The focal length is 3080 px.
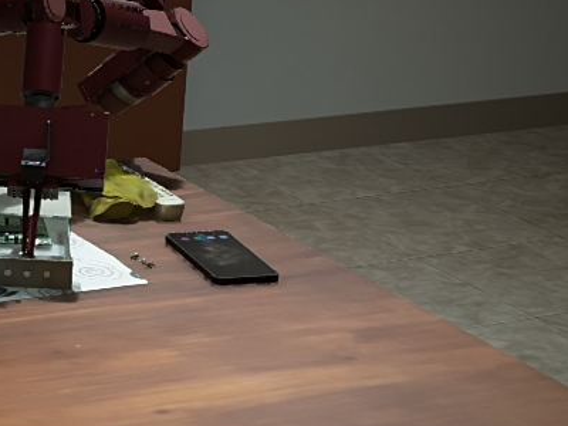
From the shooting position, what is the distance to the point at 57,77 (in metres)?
3.544

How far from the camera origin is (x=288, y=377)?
10.887ft

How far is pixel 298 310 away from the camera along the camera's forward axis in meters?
3.530

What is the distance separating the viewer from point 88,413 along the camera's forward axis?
316.6 cm

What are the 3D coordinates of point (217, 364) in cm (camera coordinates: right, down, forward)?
(-7.1, 16.4, 333.8)

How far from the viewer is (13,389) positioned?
10.545 ft

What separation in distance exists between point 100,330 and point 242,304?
199mm

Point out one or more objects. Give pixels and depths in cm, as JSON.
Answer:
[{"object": "black smartphone", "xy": [219, 259], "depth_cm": 365.2}, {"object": "white remote control", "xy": [171, 202], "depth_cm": 380.7}]

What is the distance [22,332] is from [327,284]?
1.379 feet

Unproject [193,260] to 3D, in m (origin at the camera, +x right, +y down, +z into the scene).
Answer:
(-0.107, 0.056, 3.644)

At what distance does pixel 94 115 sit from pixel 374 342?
0.415 meters

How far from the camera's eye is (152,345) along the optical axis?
11.080 ft

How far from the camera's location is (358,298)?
3.586 metres

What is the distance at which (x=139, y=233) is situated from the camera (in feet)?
12.317

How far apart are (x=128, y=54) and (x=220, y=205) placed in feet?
0.733
